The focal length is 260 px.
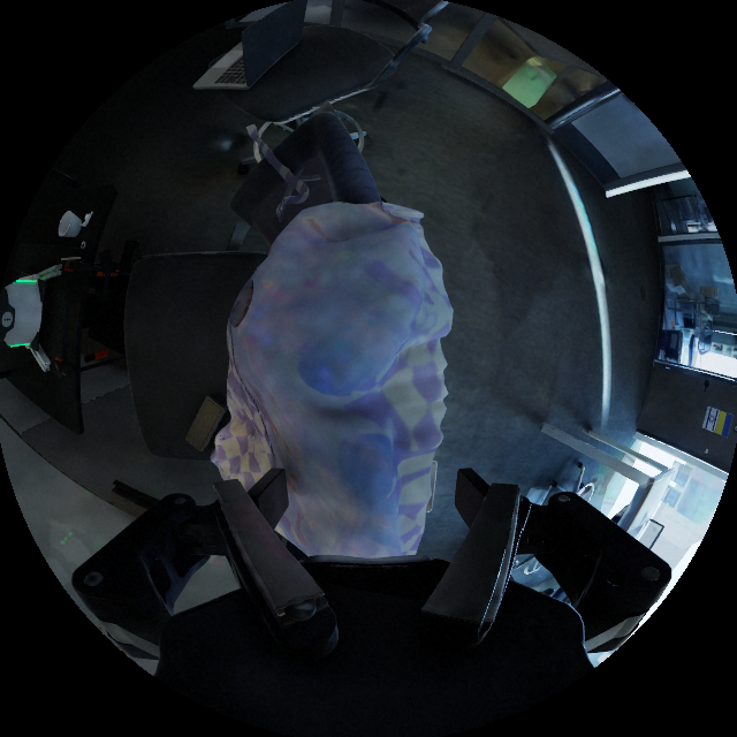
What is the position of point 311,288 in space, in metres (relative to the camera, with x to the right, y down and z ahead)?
(-0.021, -0.030, 0.091)

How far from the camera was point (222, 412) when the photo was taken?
466mm

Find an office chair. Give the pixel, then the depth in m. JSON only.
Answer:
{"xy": [294, 85], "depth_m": 0.356}

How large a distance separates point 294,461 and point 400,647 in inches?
3.72

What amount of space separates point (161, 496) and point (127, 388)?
821 mm

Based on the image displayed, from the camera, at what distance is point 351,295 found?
0.286ft

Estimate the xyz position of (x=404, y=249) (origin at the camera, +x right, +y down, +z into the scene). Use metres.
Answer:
(0.014, -0.044, 0.089)

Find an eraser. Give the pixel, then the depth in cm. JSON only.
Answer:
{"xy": [200, 424], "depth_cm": 46.0}

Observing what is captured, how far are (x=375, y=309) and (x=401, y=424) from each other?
55 millimetres

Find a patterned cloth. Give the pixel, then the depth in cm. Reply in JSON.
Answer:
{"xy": [372, 356], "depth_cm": 8.5}

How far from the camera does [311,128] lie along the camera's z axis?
0.343 feet

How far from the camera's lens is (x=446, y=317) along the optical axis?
0.334 ft

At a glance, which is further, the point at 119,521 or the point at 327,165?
the point at 119,521

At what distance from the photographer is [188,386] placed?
0.47 m

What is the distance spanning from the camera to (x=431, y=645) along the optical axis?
2.6 centimetres

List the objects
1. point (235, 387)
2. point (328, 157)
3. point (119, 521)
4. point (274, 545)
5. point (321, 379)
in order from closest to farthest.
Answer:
point (274, 545) < point (321, 379) < point (328, 157) < point (235, 387) < point (119, 521)

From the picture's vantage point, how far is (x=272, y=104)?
1.188 ft

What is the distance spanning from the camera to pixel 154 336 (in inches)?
17.35

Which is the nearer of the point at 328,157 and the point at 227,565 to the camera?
the point at 328,157

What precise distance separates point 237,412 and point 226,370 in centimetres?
37.0
